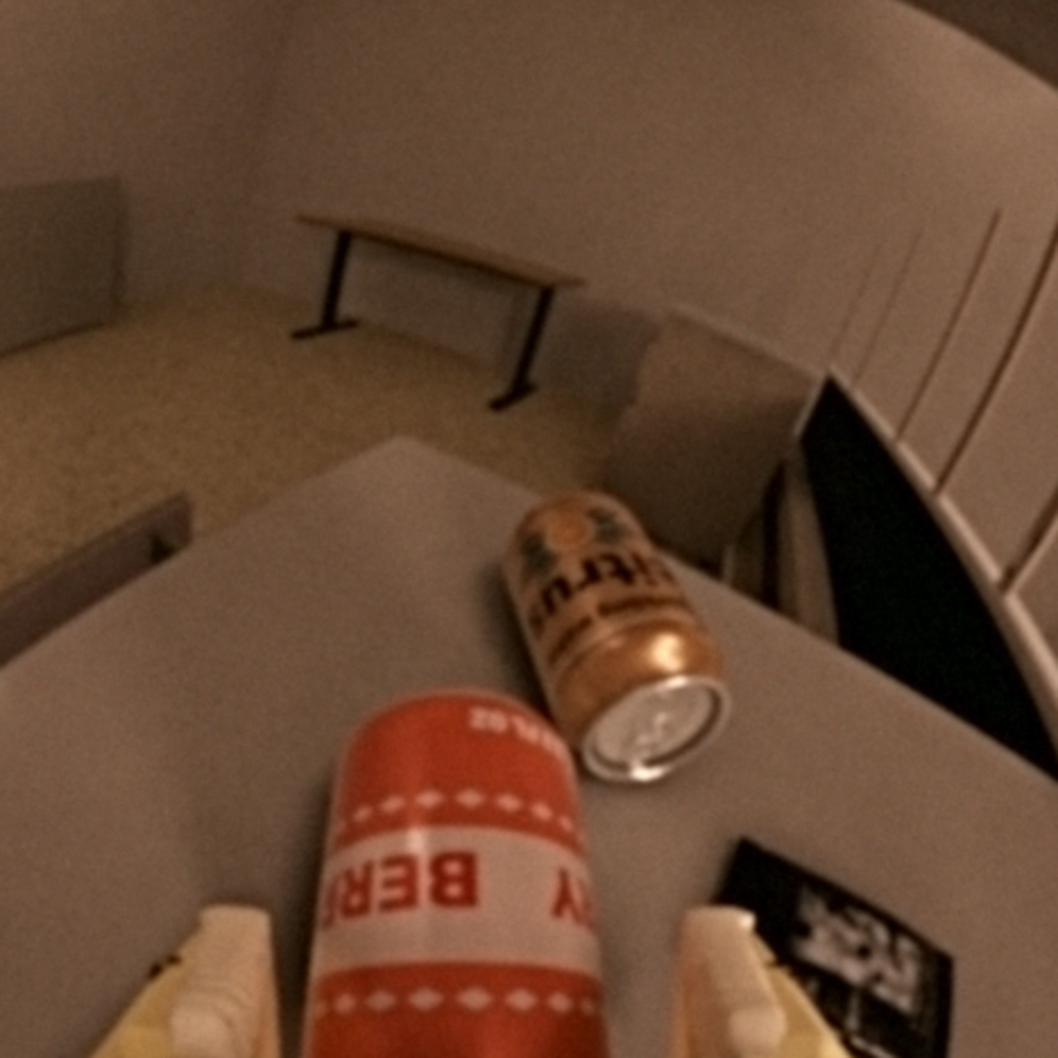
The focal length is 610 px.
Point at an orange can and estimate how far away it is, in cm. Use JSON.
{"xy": [610, 658], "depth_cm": 19.3}
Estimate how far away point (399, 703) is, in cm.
15.1
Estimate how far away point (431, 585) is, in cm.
28.6
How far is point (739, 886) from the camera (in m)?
0.19
